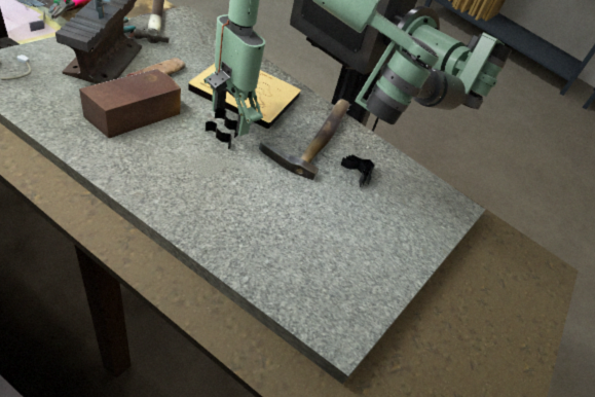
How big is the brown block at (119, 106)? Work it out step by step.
Real size ≈ 18.4 cm
Edges: (83, 116), (180, 91)
Size in pixels = sqrt((180 - 83)^2 + (116 - 91)^2) = 100 px
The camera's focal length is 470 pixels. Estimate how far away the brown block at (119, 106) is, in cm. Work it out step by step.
Depth = focal length * real size / size in pixels = 470 * 18.4 / 100 = 86.5 cm
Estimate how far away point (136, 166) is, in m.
0.874
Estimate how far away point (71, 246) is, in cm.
175.2
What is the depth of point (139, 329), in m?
1.632
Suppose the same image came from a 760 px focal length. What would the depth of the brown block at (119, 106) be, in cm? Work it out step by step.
Depth = focal length * real size / size in pixels = 760 * 18.4 / 100 = 139.8 cm
